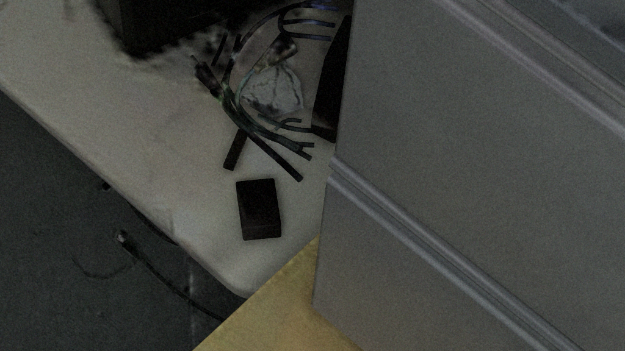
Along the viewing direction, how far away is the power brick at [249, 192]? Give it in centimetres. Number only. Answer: 161
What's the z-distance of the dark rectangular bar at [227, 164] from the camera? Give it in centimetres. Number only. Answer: 165
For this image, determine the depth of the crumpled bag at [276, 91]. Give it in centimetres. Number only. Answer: 170
